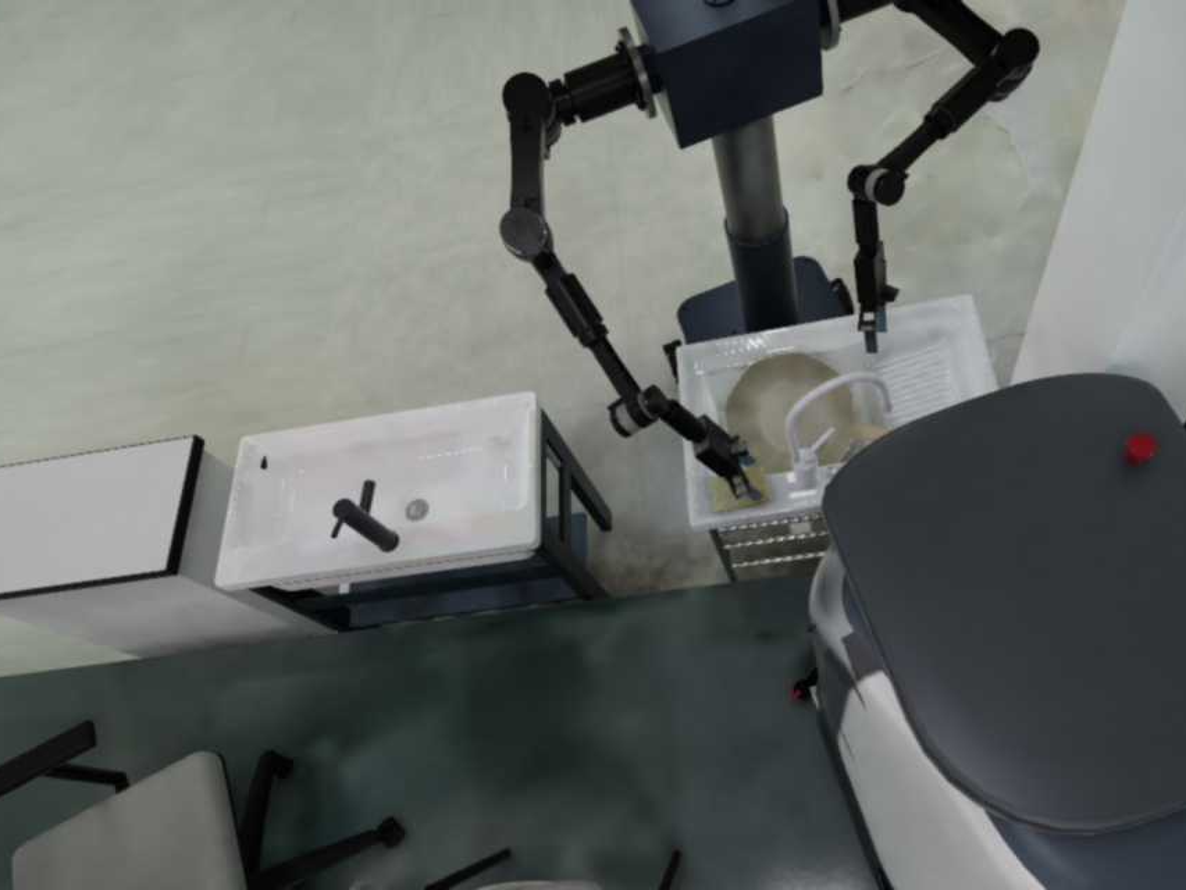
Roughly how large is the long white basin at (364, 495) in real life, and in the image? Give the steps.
Physical size ~ 94.4 cm
Edge pixels: (222, 539), (597, 490)
Size in the image = sqrt((597 - 222)**2 + (539 - 490)**2) = 378 px
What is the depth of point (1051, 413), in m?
1.263
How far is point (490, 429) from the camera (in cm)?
217.5
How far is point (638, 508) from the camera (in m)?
2.748
